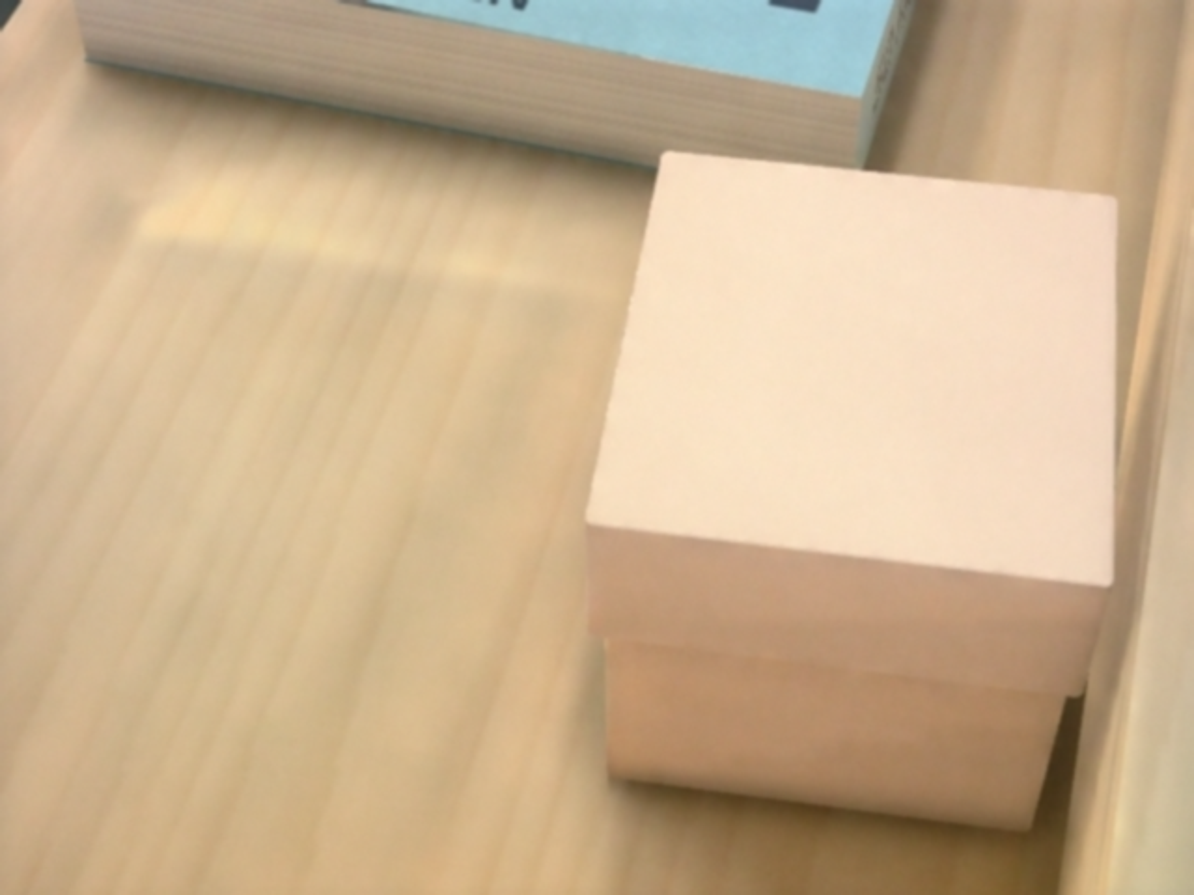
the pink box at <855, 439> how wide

approx. 55 mm

